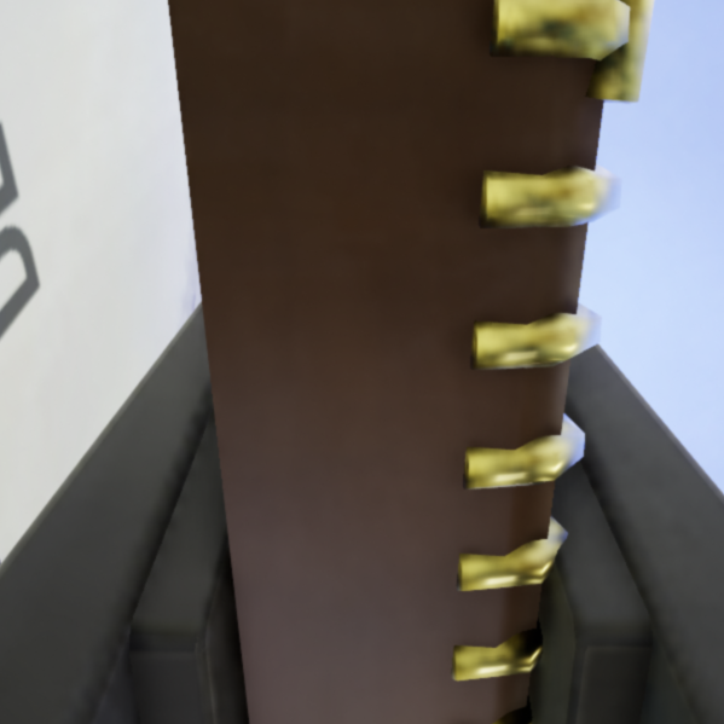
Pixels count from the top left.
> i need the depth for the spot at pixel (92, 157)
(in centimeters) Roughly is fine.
18 centimeters.
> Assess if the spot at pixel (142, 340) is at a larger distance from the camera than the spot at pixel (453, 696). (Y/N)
Y.
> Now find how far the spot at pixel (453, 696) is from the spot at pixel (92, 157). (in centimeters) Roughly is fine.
16 centimeters.
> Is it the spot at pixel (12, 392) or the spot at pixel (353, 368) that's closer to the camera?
The spot at pixel (353, 368).
